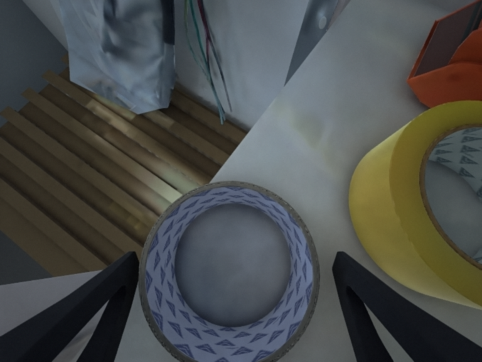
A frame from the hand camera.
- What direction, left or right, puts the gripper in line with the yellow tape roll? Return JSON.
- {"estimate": "right"}
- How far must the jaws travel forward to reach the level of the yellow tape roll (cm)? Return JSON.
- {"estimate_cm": 1.9}
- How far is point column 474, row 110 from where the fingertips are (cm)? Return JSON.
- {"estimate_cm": 15.5}
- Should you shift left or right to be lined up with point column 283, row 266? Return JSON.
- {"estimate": "right"}
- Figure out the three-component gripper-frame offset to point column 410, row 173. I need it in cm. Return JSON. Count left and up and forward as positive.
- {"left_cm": -8.9, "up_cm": 3.6, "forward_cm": 2.4}
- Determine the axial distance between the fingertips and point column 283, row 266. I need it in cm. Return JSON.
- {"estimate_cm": 1.9}
